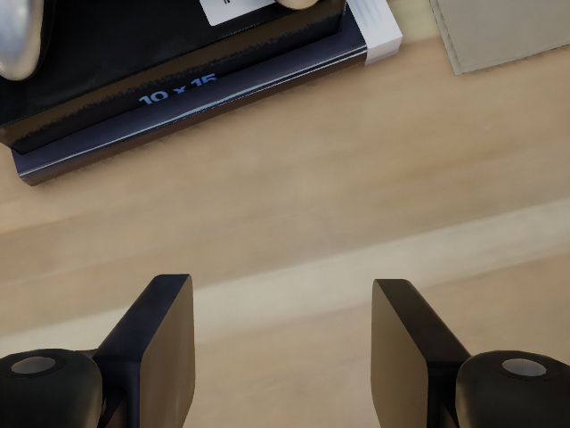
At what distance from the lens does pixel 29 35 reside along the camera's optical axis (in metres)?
0.238

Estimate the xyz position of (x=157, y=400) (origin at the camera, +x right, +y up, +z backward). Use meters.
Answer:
(-0.016, -0.023, -0.072)

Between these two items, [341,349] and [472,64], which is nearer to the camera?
[341,349]

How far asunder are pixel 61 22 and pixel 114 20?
0.080 ft

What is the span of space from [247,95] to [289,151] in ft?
0.117

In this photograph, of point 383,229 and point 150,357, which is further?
point 383,229

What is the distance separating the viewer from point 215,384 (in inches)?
11.20

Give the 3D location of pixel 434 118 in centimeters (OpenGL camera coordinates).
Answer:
(7.9, 5.1, -31.1)

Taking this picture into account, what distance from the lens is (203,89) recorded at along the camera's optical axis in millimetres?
301

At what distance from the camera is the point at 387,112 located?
0.313 meters

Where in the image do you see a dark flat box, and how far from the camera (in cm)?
[298, 68], 30.1 cm

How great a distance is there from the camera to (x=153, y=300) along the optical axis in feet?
0.270

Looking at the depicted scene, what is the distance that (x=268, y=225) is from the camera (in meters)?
0.301

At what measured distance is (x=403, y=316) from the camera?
0.255ft

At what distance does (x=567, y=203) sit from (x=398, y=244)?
8.8 cm

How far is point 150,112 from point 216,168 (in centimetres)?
4.3

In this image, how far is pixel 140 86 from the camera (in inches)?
10.86

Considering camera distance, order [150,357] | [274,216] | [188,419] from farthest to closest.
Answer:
[274,216], [188,419], [150,357]
